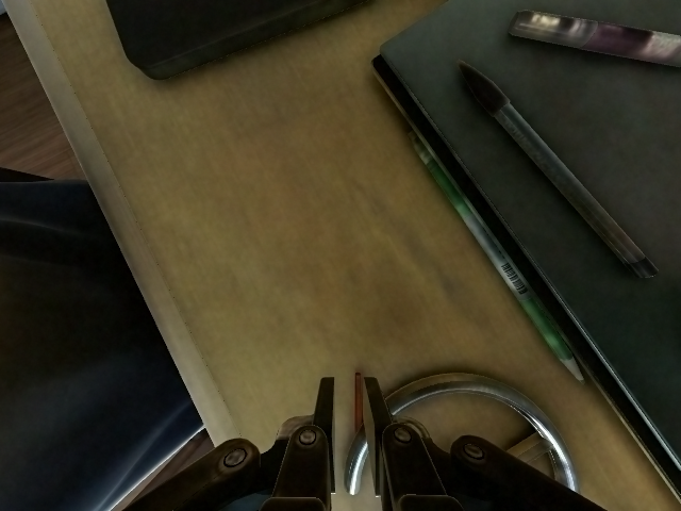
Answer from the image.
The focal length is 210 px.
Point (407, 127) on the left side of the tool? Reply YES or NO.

NO.

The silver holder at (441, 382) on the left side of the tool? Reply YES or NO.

NO.

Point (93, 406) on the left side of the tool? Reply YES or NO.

YES.

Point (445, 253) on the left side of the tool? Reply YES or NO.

NO.

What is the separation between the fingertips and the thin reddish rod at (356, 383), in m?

0.023

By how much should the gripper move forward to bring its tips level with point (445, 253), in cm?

2.2

